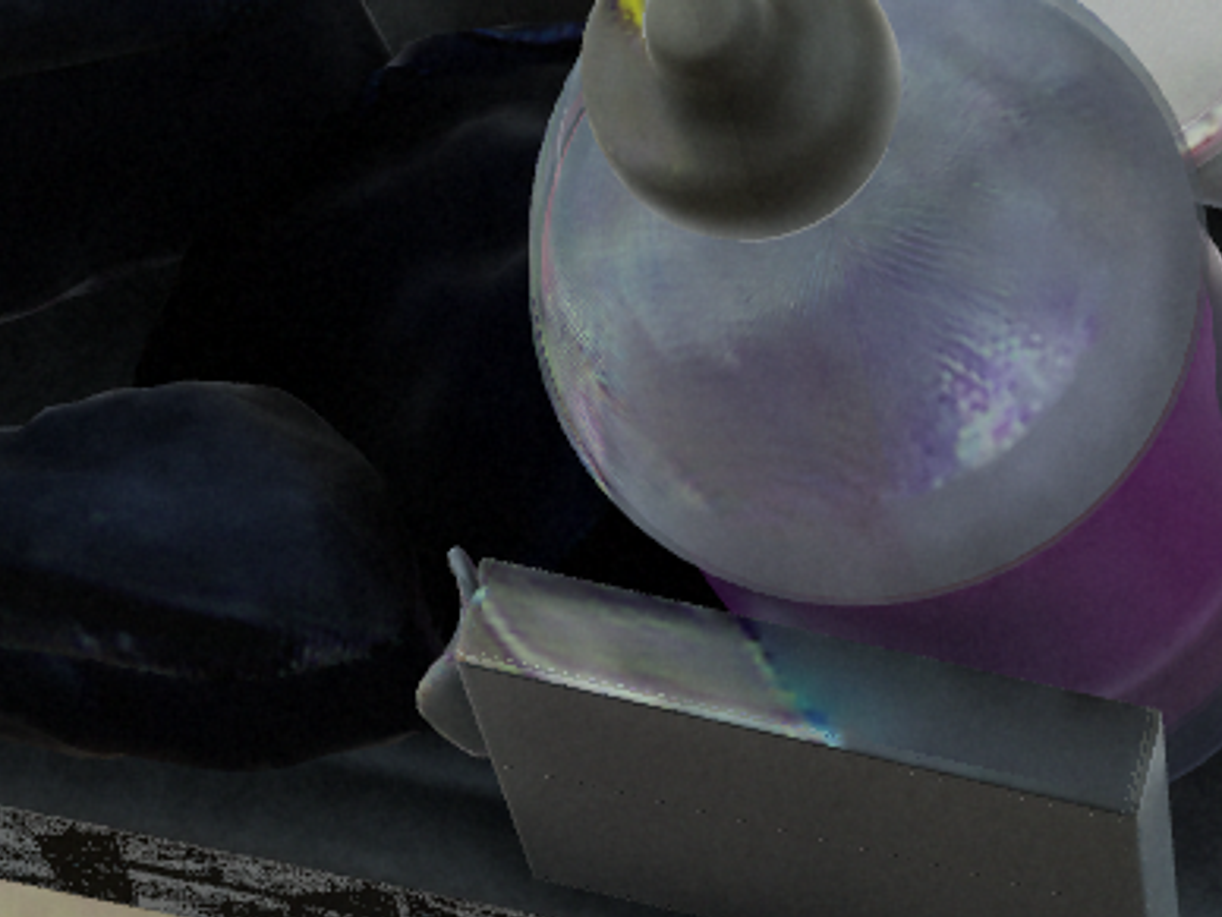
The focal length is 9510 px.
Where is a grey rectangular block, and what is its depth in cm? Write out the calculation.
Pixel: (1031, 896)
Endpoints: (416, 693), (1174, 870)
Size in pixels = sqrt((1174 - 416)**2 + (870 - 693)**2) = 778 px
Physical size ~ 7.8 cm
Depth = focal length * physical size / size in pixels = 9510 * 7.8 / 778 = 95.3 cm
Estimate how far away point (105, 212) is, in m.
1.01
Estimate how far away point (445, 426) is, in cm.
98.6
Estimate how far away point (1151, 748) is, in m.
0.92
